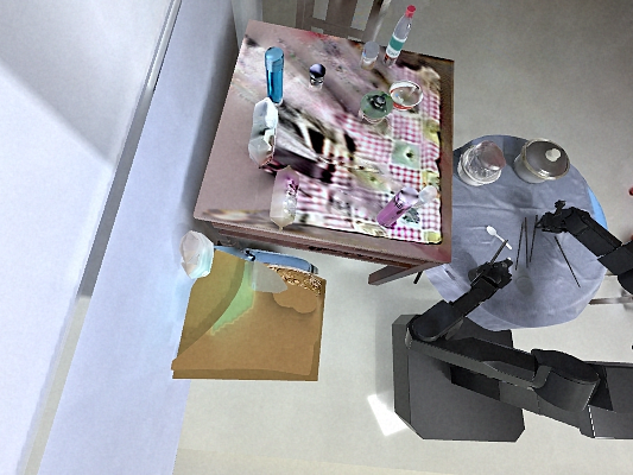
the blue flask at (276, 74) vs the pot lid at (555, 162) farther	The pot lid.
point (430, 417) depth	1507 mm.
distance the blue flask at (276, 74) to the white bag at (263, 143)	257 mm.
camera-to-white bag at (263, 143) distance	1033 mm.
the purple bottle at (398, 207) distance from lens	950 mm.
